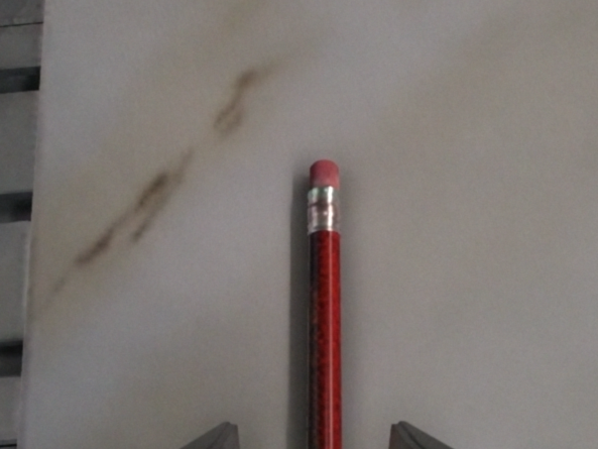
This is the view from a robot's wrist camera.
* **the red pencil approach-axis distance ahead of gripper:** 1.6 centimeters
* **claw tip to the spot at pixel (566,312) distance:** 7.0 centimeters
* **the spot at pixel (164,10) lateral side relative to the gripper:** left
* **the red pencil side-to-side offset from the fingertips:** right: 0.3 centimeters
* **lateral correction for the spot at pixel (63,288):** left: 6.0 centimeters
